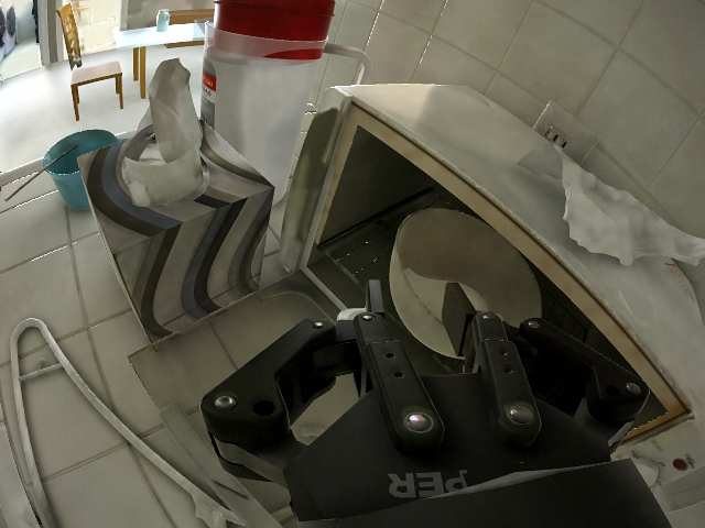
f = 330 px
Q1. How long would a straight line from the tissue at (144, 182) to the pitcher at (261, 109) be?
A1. about 6 in

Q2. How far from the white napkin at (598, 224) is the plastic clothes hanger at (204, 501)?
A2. about 12 in

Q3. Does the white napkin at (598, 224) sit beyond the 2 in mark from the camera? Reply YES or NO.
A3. YES

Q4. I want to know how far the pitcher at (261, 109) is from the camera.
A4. about 11 in

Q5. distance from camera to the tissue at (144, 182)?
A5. about 6 in

